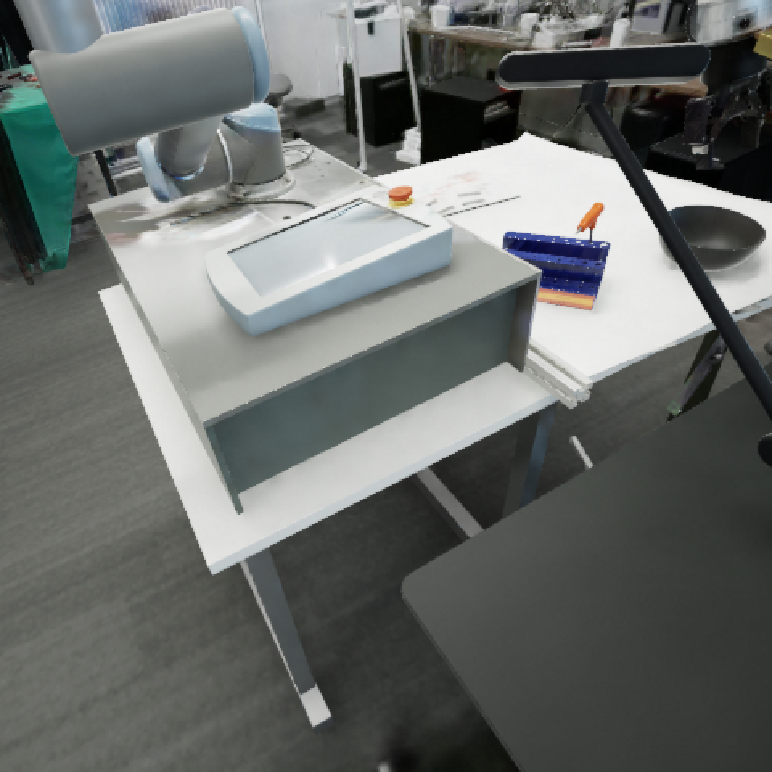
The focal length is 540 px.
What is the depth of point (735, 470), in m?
0.74
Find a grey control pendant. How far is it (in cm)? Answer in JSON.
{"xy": [327, 267], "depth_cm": 77.4}
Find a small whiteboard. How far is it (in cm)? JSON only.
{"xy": [465, 180], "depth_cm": 144.2}
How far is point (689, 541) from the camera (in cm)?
67.5
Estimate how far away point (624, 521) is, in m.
0.70
